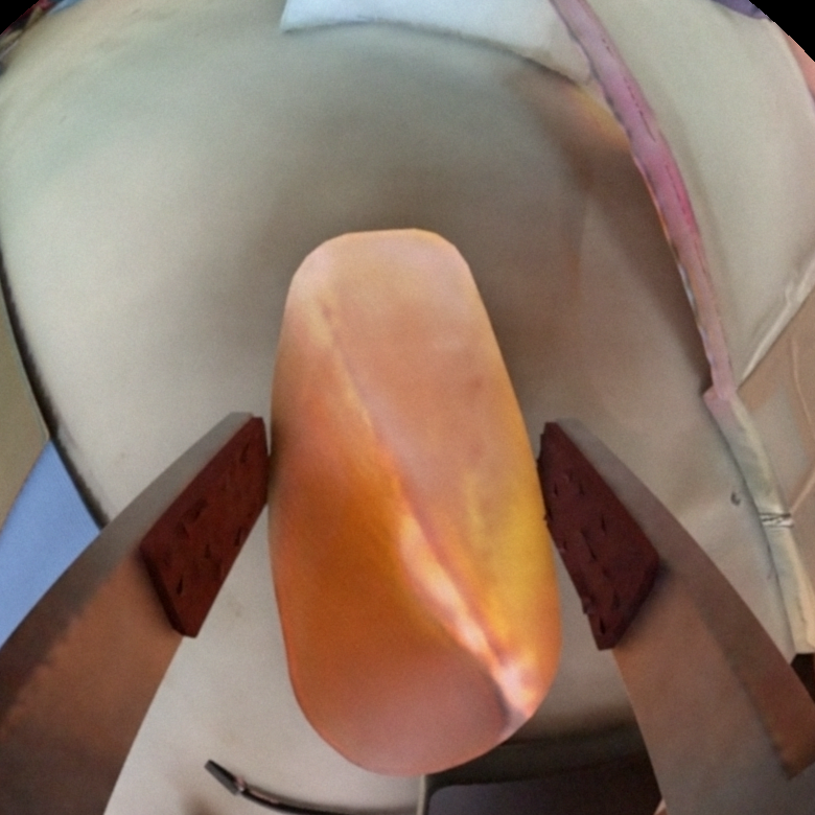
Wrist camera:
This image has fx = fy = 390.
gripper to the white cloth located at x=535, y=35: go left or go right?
right
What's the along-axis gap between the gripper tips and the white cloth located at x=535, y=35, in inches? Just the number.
4.8
